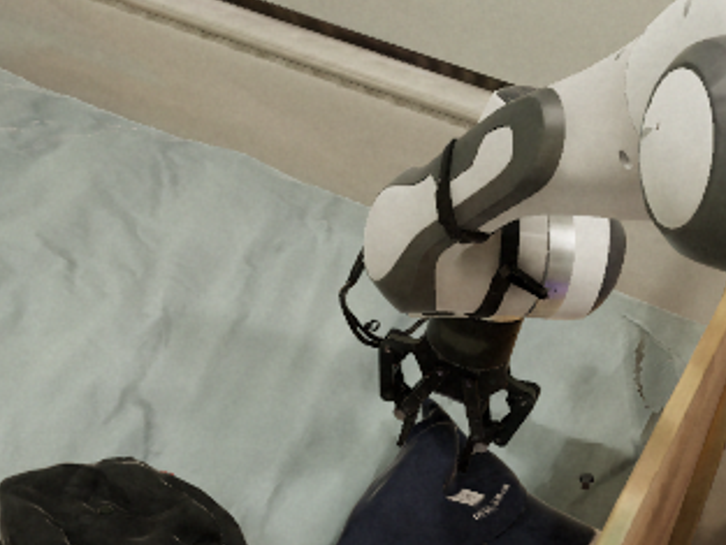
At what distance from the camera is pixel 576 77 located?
31.07 inches

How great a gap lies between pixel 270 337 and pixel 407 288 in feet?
1.807

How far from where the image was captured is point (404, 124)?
2.197m

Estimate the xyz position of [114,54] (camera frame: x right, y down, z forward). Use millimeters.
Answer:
(-410, -362, 2381)

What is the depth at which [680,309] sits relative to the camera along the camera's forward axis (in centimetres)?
212.9

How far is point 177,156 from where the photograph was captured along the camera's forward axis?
1772 millimetres

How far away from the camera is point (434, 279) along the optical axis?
92.4 centimetres

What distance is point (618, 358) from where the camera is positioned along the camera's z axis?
1.498 m

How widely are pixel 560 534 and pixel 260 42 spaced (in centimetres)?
127.3

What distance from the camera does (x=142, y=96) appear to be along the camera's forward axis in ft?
7.858

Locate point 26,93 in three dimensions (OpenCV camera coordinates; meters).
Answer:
(-0.433, -0.230, 1.861)

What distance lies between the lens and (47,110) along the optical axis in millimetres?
1848

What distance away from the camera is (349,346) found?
57.24 inches

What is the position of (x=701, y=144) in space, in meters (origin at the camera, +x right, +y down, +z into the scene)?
(0.138, -0.052, 0.556)
